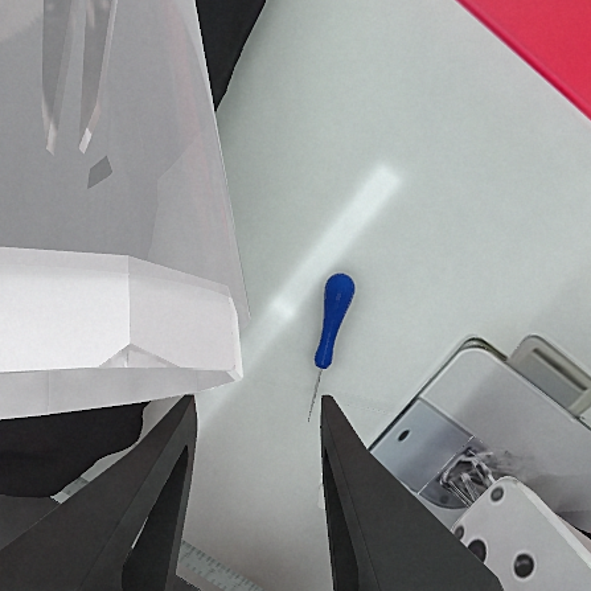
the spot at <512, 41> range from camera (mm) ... 300
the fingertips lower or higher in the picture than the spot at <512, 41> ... lower
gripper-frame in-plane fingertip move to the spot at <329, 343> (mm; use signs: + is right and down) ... 40, 97
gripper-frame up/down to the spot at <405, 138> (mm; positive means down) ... -33
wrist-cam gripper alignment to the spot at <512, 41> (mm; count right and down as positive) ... 154, -90
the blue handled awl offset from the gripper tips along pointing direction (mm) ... 163
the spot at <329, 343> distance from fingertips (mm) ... 189
